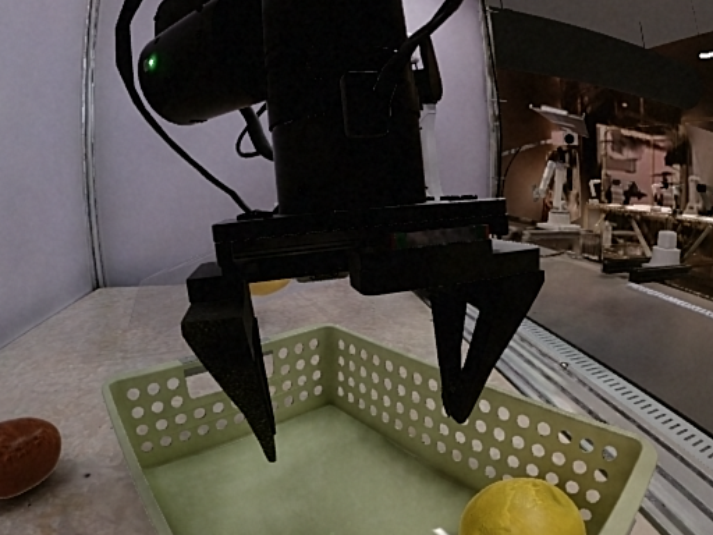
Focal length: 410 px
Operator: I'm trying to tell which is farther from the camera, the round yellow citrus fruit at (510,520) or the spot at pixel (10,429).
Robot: I think the spot at pixel (10,429).
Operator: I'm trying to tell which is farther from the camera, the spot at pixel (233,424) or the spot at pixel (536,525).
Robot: I think the spot at pixel (233,424).
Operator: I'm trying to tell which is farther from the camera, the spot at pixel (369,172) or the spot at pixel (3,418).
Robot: I think the spot at pixel (3,418).
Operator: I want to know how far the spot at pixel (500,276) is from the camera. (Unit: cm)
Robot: It's 13.8 centimetres away.
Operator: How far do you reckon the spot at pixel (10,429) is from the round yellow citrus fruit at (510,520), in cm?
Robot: Somewhere around 32.4 centimetres.
